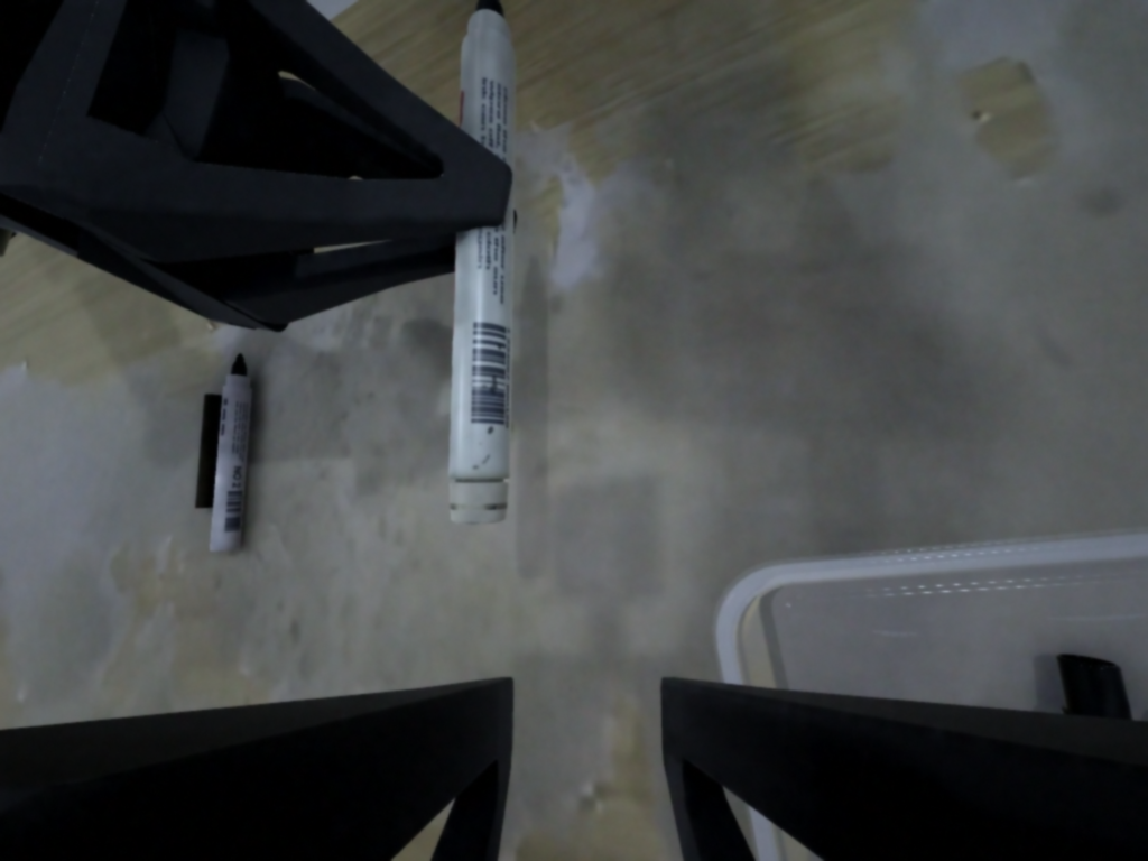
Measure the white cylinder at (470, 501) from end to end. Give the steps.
Physical size ≈ 1.3 cm
Edges: (449, 501), (507, 501)
Apparent size = 507 − 449 = 58 px
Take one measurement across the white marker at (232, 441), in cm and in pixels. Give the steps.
Physical size ≈ 12.2 cm
Edges: (224, 550), (240, 353)
Apparent size = √((240 − 224)² + (550 − 353)²) = 198 px
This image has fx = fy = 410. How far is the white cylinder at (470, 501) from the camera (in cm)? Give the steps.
Depth = focal length × physical size / apparent size = 410 × 1.3 / 58 = 9.2 cm
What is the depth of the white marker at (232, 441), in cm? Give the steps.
Depth = focal length × physical size / apparent size = 410 × 12.2 / 198 = 25.3 cm
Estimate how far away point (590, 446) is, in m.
0.18
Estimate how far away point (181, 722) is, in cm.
2.3
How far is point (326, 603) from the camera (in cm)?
22.9
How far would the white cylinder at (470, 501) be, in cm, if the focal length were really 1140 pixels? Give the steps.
Depth = focal length × physical size / apparent size = 1140 × 1.3 / 58 = 25.6 cm
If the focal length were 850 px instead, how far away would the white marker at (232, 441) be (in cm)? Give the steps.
Depth = focal length × physical size / apparent size = 850 × 12.2 / 198 = 52.4 cm
